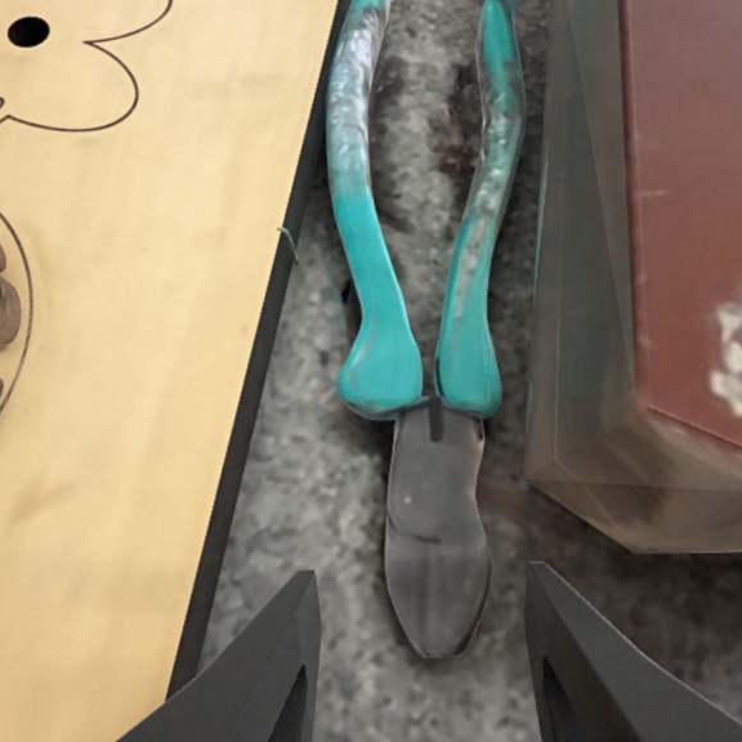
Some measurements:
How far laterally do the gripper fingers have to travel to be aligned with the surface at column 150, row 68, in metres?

Left by 0.064 metres.

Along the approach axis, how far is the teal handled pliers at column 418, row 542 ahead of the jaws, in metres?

0.015 metres.

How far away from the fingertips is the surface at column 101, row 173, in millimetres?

115 millimetres.

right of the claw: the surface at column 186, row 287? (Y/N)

N.

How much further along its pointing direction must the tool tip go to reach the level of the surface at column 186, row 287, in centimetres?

4.6 centimetres.

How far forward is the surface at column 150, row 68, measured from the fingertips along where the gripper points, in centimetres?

8.4 centimetres.

